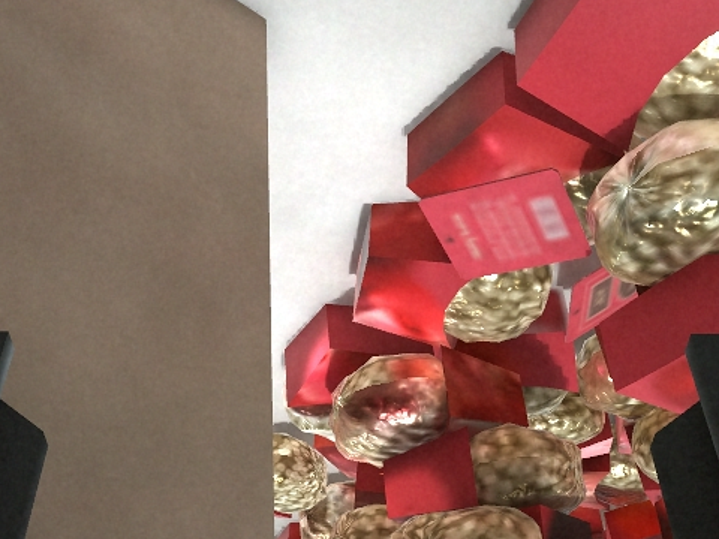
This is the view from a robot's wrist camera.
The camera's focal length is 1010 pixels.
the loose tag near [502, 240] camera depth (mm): 406
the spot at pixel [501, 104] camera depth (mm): 359
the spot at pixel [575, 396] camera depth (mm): 574
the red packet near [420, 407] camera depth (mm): 465
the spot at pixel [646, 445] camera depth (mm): 529
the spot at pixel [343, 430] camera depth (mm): 483
